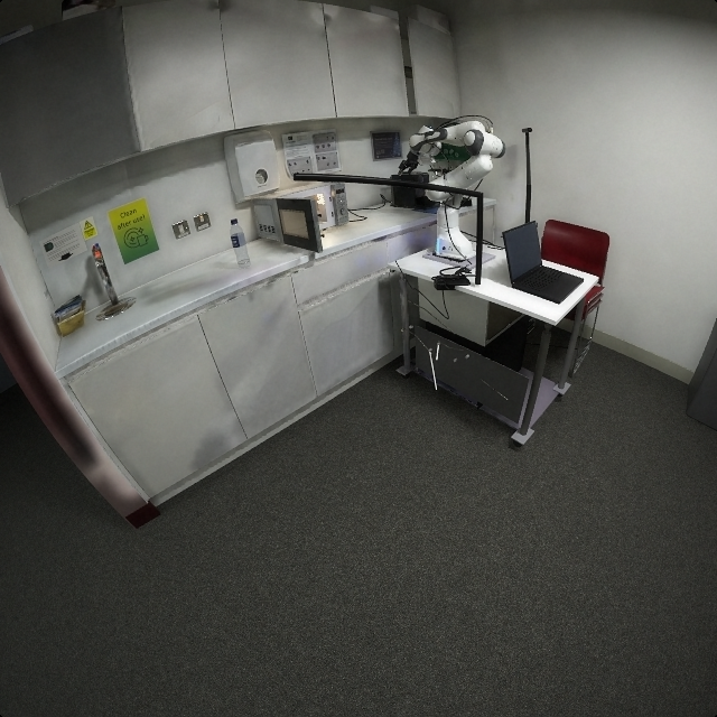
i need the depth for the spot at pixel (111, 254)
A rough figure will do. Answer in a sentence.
The distance between the lens and the spot at pixel (111, 254) is 4 feet.
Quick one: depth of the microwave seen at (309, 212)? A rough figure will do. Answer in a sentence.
The distance between the lens and the microwave seen at (309, 212) is 4 feet.
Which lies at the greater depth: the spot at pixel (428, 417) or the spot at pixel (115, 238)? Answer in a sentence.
For the spot at pixel (428, 417) versus the spot at pixel (115, 238), the deeper object is the spot at pixel (428, 417).
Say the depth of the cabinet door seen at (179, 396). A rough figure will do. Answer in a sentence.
The cabinet door seen at (179, 396) has a depth from the camera of 4 feet.
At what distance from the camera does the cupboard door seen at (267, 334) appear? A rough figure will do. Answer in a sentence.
The cupboard door seen at (267, 334) appears at a camera distance of 5 feet.
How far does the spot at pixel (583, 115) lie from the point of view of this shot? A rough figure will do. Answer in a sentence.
The z-distance from the camera to the spot at pixel (583, 115) is 5 feet.
